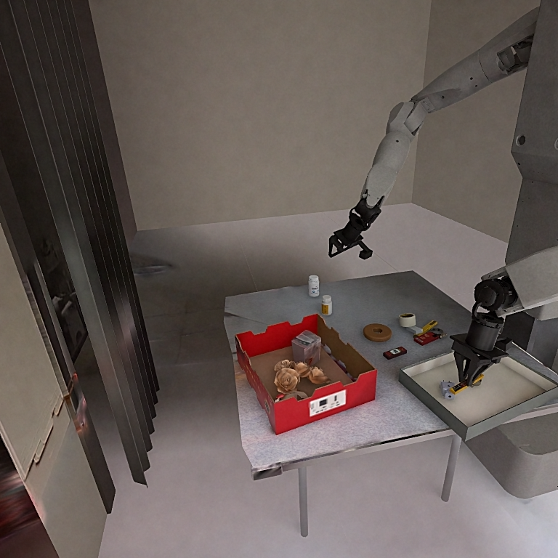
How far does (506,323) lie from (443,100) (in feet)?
2.574

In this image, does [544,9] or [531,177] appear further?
[531,177]

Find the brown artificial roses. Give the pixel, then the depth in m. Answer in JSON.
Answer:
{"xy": [284, 381], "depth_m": 0.933}

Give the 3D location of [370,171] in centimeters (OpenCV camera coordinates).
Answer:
(29.7, -34.9, 122.5)

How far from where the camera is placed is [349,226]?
1.254 meters

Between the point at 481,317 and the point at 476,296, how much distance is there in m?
0.048

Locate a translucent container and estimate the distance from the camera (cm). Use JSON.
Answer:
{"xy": [305, 350], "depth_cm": 99.4}

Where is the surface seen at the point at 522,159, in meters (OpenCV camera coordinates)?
(0.670, -0.329, 1.035)

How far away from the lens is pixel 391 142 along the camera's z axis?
126.9 cm

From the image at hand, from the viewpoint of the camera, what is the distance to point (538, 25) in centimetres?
92.1

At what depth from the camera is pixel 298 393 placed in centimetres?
91.3

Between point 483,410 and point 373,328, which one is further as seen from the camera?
point 373,328

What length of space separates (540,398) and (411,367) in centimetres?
28.3

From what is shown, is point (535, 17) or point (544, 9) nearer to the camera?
point (544, 9)

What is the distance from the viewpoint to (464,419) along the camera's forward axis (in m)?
0.841

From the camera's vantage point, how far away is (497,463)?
1213 mm

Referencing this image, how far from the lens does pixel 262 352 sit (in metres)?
1.097

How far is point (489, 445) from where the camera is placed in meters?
1.238

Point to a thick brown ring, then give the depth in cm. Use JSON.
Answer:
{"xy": [368, 330], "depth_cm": 115.7}

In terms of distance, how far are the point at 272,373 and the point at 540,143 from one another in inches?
35.98
